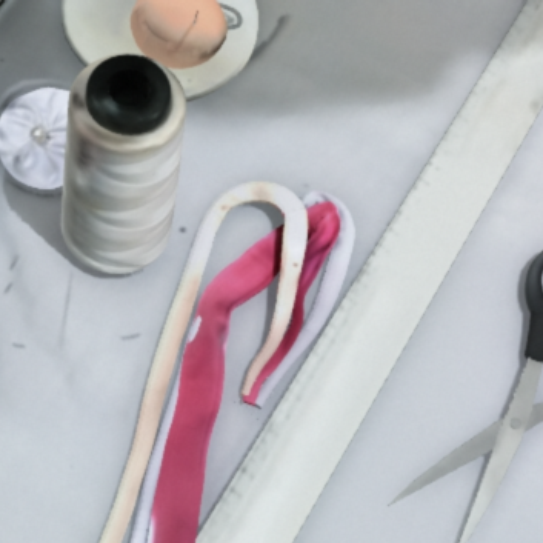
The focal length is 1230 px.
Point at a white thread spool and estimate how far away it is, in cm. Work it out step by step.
Location: (126, 96)
Edges: (64, 159), (179, 167)
Apparent size = √((179 − 64)² + (167 − 159)²) = 115 px
Real size ≈ 4.4 cm
Distance from the camera = focal length × real size ÷ apparent size = 1230 × 4.4 ÷ 115 = 47.1 cm
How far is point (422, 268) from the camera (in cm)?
54.1
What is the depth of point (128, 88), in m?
0.454
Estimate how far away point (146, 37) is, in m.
0.564
